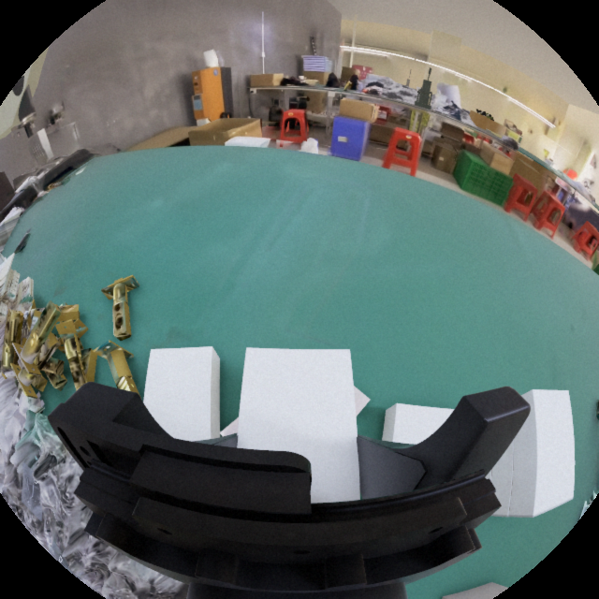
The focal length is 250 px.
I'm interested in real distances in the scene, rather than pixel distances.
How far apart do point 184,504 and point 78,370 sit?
0.930 feet

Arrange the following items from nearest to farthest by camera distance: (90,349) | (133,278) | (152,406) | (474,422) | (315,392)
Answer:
(474,422) → (315,392) → (152,406) → (90,349) → (133,278)

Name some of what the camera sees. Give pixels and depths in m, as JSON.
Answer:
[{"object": "brass latch", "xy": [124, 331], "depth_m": 0.246}]

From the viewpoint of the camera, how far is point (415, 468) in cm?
6.0

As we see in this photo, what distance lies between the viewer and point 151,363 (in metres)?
0.209

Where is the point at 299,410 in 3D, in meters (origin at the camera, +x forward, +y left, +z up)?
(0.135, 0.000, -0.066)

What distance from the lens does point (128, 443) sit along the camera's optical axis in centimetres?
3.1

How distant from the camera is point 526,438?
11.9 cm

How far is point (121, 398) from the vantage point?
0.139 ft

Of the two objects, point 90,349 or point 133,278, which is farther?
point 133,278

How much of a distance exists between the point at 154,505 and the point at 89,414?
1.07 inches

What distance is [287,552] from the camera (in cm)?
2.1

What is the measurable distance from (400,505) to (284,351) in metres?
0.134

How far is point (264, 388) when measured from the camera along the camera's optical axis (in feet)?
0.470

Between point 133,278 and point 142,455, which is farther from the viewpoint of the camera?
point 133,278

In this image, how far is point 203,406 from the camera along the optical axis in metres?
0.189

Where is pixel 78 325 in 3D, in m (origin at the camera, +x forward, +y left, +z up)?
(0.241, 0.306, -0.036)

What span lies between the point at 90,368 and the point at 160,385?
124mm
